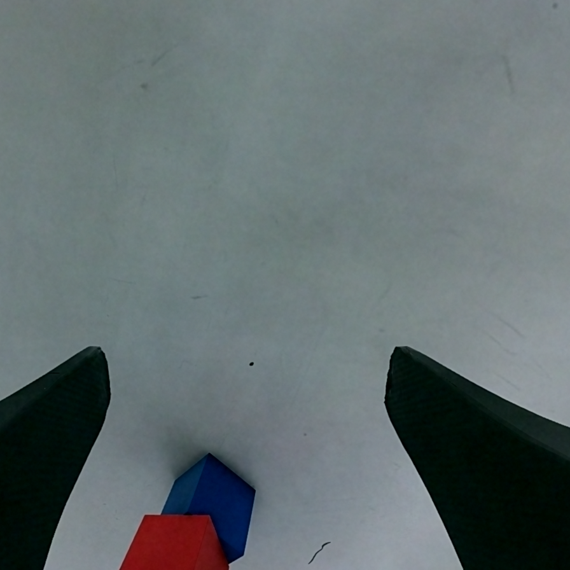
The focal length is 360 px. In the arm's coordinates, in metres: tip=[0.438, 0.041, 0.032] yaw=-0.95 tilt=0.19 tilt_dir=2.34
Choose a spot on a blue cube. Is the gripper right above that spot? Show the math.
Blue cube: pixel (201, 490)
Where the gripper would land: (282, 259)
Gap right in the image: about -0.048 m
Gap up in the image: about -0.170 m
Image right, in the arm's axes = (cos(yaw), sin(yaw)) = (cos(-0.95), sin(-0.95)) = (0.582, -0.813)
Image up, in the arm's axes = (-sin(yaw), cos(yaw)) = (0.813, 0.582)
Move = gap right * image right + gap up * image up = -0.048 * (0.582, -0.813) + (-0.170) * (0.813, 0.582) = (-0.166, -0.060) m
Goal = tip + move = (0.438, 0.041) + (-0.166, -0.060) = (0.272, -0.019) m
Length of the move = sqrt((-0.166)^2 + (-0.060)^2) = 0.177 m
Lined up (within 0.02 m)? 0.177 >= 0.02, so no
